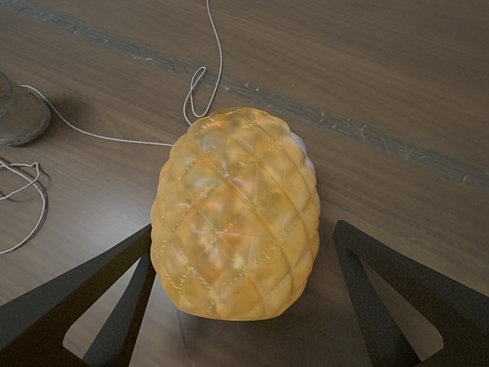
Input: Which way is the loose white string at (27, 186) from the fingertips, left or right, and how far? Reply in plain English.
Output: Roughly 170mm to the left.
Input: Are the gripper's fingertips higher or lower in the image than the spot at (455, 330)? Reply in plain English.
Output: In the image, the gripper's fingertips appear higher than the spot at (455, 330).
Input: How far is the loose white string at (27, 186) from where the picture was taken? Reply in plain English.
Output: Approximately 148mm.
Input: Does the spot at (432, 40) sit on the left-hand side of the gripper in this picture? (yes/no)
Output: No
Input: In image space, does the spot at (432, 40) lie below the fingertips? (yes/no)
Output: No.
